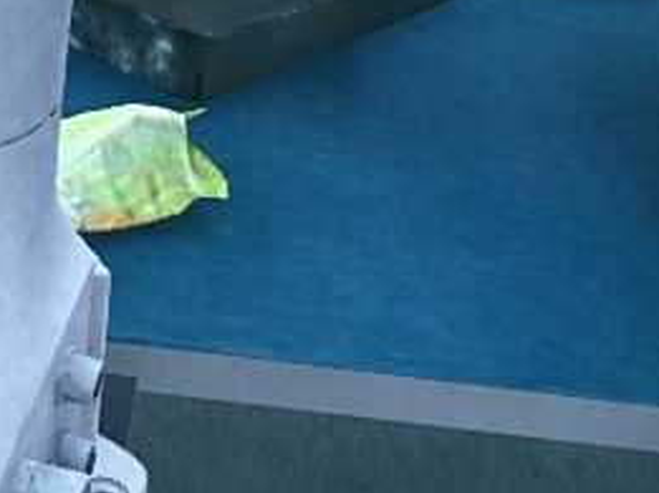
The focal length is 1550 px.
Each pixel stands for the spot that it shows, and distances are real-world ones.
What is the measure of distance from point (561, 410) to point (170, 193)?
0.632 ft

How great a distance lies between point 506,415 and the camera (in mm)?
635

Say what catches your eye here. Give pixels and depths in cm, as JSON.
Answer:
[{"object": "yellow snack bag", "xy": [117, 170], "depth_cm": 66.6}]

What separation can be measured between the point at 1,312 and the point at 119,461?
0.109m

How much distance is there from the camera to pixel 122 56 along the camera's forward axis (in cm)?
80.5

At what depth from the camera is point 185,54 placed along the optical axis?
779 mm

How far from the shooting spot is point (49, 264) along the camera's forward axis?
0.441 metres

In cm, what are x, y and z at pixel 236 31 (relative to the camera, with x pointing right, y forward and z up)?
(-4.7, 78.3, 10.7)

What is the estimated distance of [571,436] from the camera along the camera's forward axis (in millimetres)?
642

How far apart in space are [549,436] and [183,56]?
27.7cm

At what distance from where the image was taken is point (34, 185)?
42.2 centimetres

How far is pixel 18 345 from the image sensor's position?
0.417 meters

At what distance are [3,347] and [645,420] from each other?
0.318 metres

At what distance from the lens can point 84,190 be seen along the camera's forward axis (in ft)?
2.152

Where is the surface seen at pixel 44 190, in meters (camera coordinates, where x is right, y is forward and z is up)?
(-0.079, 0.430, 0.015)
